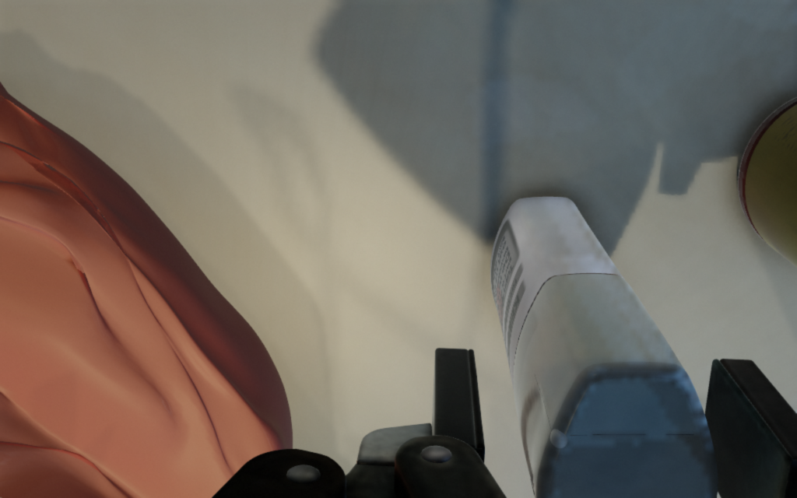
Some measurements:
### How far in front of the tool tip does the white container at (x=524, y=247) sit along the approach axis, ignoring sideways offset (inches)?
2.0 inches.

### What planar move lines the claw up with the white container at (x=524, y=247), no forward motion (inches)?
Left by 0.3 inches, up by 0.6 inches.

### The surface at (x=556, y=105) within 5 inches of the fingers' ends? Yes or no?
Yes.

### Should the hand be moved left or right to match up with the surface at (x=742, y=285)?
Right.

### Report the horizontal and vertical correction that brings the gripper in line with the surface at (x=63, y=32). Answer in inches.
Left by 5.2 inches, up by 2.4 inches.

